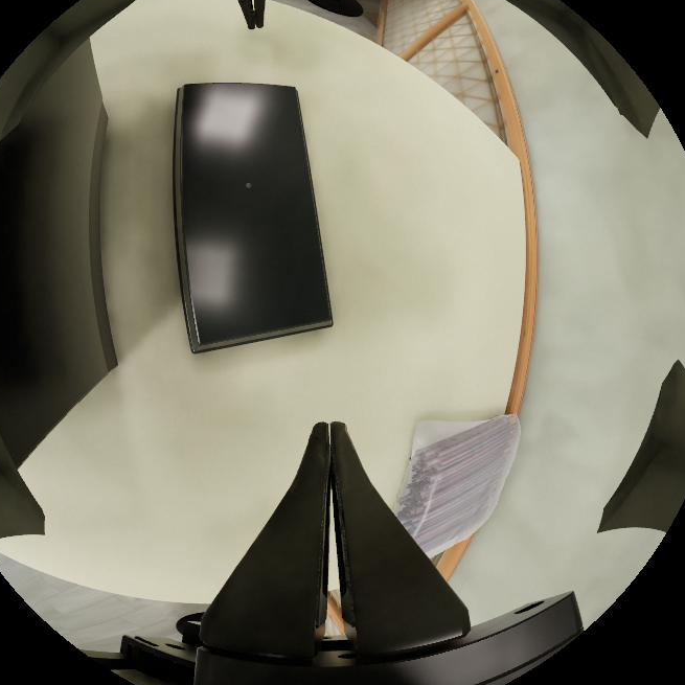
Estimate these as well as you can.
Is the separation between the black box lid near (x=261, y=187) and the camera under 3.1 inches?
No
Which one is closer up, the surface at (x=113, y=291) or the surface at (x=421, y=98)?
surface at (x=113, y=291)
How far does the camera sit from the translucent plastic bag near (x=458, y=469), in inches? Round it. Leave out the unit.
11
